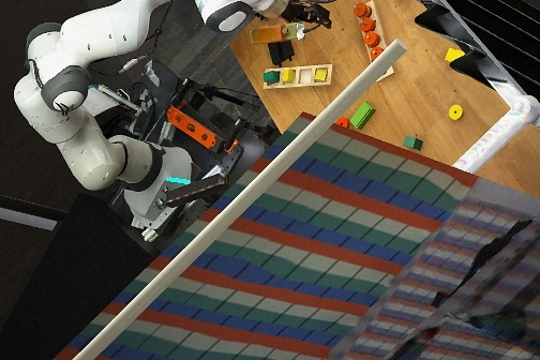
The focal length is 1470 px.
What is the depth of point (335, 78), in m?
3.73
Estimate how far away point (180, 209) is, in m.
3.81
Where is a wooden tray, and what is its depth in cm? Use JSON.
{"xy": [308, 73], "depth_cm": 378.3}
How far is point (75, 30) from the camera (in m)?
3.21
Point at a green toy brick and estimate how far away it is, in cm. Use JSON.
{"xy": [358, 122], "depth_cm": 363.1}
